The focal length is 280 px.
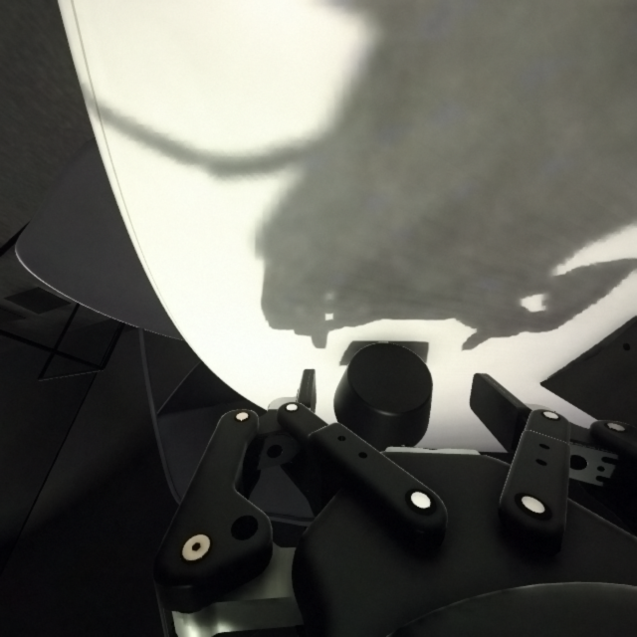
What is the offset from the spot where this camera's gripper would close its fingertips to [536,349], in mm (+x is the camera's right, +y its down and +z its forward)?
(97, -15, 9)

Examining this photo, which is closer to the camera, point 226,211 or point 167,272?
point 226,211

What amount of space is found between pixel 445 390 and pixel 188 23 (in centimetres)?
27.0

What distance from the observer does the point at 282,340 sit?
0.573ft

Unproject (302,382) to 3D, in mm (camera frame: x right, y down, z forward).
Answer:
(-8, 32, 136)

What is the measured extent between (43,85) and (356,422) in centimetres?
151.3

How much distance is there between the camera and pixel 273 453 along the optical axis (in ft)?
0.35

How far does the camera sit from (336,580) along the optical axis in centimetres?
5.4

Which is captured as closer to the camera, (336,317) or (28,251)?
(336,317)

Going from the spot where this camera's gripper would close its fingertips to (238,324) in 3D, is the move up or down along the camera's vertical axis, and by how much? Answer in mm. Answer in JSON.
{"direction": "up", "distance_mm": 31}

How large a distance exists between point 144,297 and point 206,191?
2.076ft

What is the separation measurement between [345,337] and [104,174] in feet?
1.50

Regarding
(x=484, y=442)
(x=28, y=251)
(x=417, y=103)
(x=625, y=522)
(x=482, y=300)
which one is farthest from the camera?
(x=28, y=251)

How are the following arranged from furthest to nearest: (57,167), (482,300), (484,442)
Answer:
(57,167), (484,442), (482,300)

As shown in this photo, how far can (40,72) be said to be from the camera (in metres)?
0.92

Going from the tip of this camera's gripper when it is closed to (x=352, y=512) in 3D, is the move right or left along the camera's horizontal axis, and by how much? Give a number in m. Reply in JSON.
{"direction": "left", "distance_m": 0.033}

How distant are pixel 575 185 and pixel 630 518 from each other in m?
0.11

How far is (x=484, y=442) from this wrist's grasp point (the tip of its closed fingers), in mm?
444

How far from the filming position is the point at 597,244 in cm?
10.1

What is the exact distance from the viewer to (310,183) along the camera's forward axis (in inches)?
3.32

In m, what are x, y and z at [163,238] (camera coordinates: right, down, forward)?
(-0.059, -0.030, 0.105)

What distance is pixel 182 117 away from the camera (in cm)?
7.0

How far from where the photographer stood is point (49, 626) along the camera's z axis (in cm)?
113.3

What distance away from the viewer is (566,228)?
0.313ft

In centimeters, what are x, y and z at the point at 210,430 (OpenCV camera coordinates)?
(-25.0, 25.9, 63.7)

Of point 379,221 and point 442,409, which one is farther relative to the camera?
point 442,409

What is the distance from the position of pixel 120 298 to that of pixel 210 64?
703 millimetres
